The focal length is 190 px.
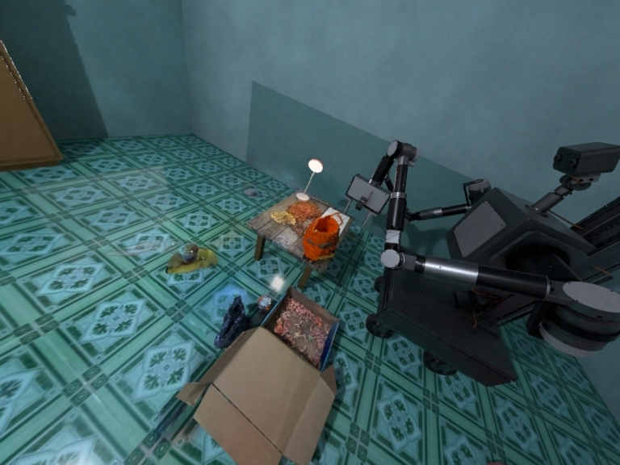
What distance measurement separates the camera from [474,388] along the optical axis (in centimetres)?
104.3

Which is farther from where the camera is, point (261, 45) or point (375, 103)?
point (261, 45)

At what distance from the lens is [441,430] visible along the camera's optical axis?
0.852 metres

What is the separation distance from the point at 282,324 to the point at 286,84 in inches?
75.45

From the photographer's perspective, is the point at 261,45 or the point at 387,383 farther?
the point at 261,45

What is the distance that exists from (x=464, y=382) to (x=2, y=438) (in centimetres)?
183.6

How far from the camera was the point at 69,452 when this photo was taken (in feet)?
1.757

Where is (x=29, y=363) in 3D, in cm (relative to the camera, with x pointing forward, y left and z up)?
(63.2, 95.2, -44.5)

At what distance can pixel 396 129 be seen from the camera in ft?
4.735

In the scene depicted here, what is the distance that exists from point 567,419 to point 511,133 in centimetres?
172.6

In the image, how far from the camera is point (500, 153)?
4.110 ft

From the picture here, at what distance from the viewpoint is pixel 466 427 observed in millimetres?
890

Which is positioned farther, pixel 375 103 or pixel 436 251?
pixel 436 251

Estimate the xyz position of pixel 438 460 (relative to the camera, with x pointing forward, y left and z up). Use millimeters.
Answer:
(772, -534, -946)

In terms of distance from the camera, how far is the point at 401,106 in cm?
136.8

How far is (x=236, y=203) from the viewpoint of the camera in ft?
5.273

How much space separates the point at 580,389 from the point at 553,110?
1.828m
